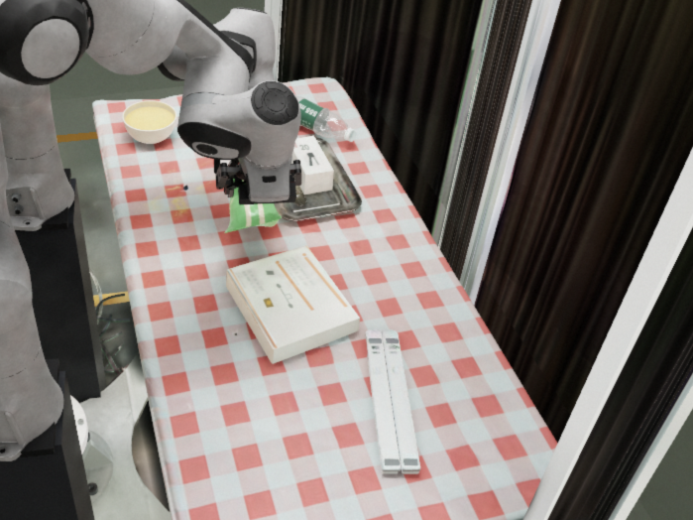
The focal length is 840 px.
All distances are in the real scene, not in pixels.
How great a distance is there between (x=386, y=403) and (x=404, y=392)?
0.039 meters

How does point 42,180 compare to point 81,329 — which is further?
point 81,329

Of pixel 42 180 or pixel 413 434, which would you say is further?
pixel 42 180

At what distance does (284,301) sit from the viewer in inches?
57.93

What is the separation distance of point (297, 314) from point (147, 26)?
0.612 metres

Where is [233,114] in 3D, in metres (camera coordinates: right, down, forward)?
(-0.161, -0.207, 1.191)

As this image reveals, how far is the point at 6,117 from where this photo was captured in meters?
1.431

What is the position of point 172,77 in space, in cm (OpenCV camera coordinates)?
(-31.5, -32.8, 150.0)

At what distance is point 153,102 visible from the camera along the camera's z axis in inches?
72.46

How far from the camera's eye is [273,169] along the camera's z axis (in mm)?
1308

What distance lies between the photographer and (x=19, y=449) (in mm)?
1238

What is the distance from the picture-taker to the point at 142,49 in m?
1.006

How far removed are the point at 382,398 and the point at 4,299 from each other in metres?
0.624

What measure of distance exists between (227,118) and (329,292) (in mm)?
424

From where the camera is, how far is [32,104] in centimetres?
140.4

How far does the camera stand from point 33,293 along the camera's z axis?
1.722 meters

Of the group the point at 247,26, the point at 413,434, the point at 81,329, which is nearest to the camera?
the point at 413,434
